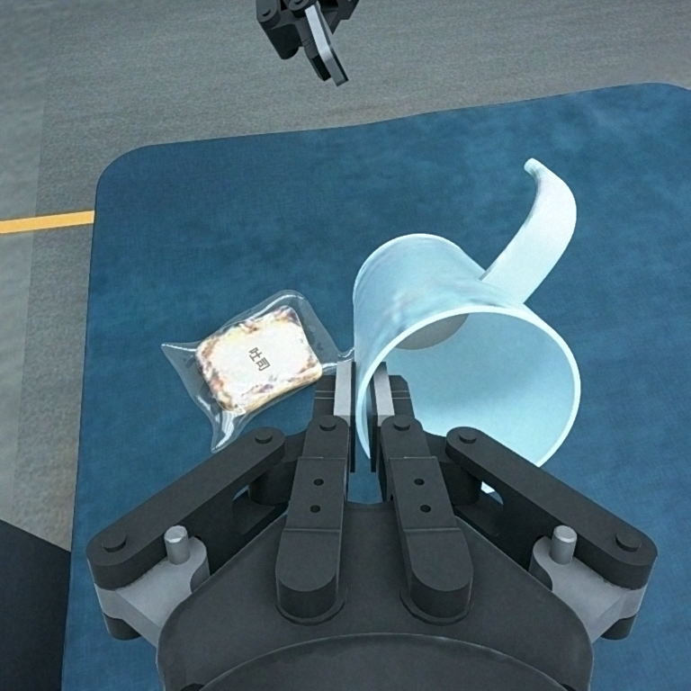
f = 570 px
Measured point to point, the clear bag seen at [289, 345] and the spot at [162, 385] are 11.4cm apart.
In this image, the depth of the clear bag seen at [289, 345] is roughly 47.7cm.
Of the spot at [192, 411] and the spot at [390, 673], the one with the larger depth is the spot at [192, 411].
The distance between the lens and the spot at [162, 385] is 48.3cm.
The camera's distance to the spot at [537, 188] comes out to 19.8cm.
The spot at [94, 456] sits 45.2cm from the camera.
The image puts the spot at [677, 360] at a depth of 49.4cm.
